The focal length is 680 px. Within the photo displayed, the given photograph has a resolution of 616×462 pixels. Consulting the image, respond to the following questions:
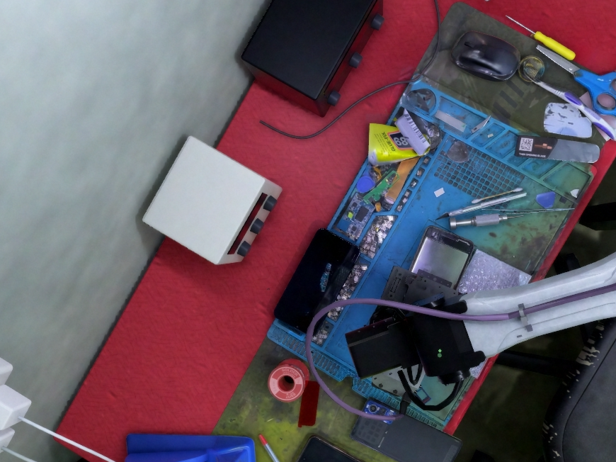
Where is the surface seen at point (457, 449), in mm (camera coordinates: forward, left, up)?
(983, -220, -323)

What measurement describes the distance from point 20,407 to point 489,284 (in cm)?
63.8

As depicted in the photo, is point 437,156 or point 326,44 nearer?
point 326,44

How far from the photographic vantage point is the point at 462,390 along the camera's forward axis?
985 millimetres

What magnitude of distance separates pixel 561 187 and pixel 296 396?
1.608 feet

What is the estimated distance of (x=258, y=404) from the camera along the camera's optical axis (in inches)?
40.26

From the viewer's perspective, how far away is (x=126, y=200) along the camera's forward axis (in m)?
0.85

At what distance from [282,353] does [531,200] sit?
43.3cm

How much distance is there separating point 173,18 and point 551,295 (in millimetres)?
467

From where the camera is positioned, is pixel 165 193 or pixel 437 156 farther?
pixel 437 156

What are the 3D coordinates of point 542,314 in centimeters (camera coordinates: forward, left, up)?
(62.8, -22.1, -7.9)

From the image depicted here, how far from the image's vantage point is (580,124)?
97.5 centimetres

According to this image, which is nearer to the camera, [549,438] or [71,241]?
[71,241]

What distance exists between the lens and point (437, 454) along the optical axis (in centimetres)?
98.8

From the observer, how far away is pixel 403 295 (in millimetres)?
875

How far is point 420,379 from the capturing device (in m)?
0.84

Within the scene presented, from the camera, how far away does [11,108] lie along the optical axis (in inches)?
21.08
